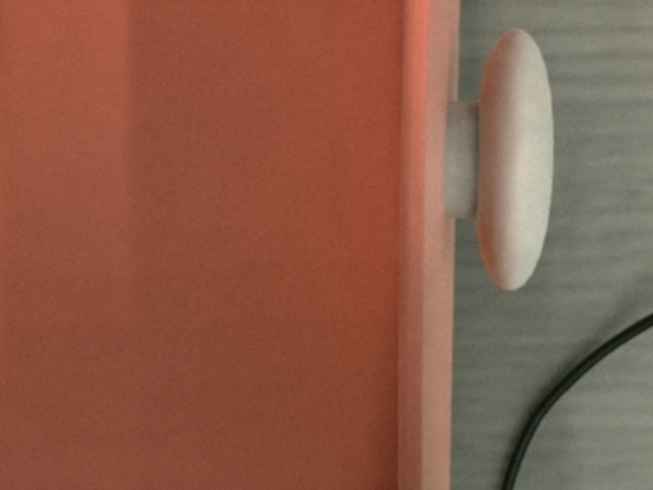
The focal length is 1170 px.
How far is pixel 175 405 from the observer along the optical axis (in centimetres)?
14.7

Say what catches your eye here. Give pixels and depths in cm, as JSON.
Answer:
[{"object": "dark cable", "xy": [579, 370], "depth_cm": 16.1}]

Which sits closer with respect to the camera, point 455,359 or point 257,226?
point 257,226

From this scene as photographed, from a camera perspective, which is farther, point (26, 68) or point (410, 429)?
point (26, 68)

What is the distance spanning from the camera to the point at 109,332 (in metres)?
0.15

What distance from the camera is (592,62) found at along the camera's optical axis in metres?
0.16

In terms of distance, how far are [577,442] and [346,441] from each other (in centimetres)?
3.9

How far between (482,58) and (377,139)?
29 mm

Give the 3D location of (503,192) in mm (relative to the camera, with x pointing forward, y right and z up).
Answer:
(100, 15, 5)

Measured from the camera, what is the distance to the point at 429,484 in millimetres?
87

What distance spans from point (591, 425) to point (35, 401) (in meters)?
0.07

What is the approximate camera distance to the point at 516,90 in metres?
0.10

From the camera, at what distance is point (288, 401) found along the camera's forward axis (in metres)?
0.14

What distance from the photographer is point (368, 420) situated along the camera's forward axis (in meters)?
0.14

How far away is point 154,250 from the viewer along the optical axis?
144mm

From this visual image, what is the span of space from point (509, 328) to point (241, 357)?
4.1 centimetres

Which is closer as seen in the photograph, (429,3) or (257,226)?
(429,3)

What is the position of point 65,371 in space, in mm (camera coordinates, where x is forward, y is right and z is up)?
(148, -32, -15)
